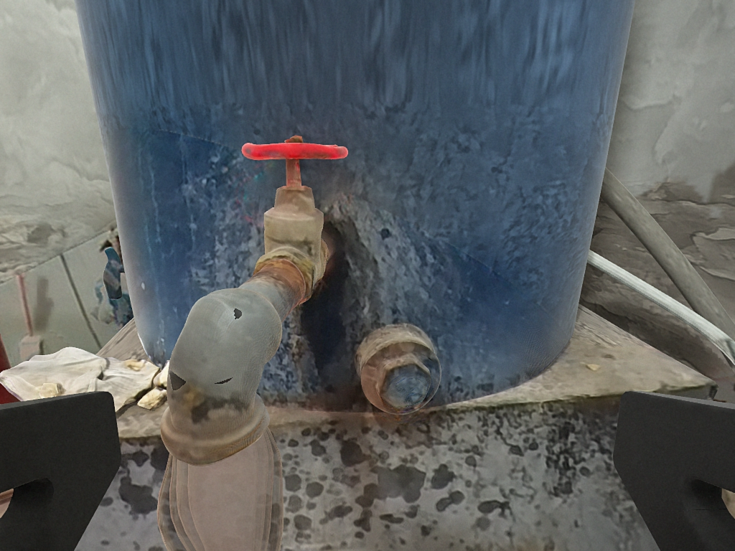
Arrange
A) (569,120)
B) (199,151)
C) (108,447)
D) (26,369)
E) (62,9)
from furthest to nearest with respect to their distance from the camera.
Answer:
(62,9) → (26,369) → (569,120) → (199,151) → (108,447)

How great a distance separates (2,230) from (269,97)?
40.48 inches

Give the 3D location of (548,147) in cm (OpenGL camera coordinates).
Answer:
(14.1, 10.0, -31.3)

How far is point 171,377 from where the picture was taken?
126 mm

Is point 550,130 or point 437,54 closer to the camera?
point 437,54

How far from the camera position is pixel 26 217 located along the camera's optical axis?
93.5cm

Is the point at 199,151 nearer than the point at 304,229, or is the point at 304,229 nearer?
the point at 304,229

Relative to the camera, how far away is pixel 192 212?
31.5 centimetres

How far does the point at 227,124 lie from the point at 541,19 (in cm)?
23.0

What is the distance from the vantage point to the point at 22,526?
0.174 feet

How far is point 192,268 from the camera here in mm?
331

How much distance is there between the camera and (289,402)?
342 millimetres

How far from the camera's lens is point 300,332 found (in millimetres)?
320

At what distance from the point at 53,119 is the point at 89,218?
0.729ft

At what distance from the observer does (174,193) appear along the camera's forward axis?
0.319 metres

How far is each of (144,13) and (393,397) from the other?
12.75 inches

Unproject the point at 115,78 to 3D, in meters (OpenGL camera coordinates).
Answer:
(-0.202, 0.158, -0.321)
